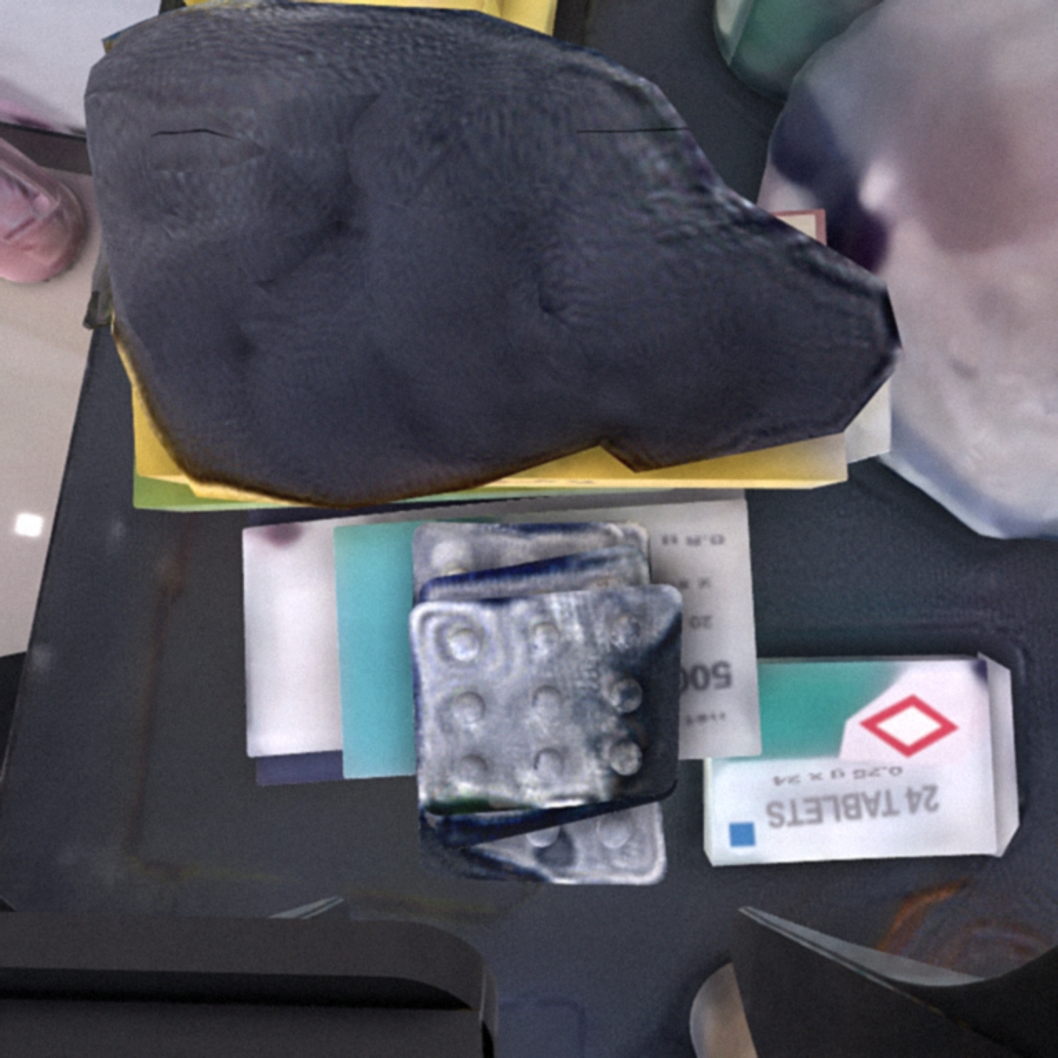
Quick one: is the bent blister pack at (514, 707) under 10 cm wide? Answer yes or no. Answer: yes
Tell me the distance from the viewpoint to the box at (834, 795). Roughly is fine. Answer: 28 cm
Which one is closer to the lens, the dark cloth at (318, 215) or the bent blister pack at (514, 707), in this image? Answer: the dark cloth
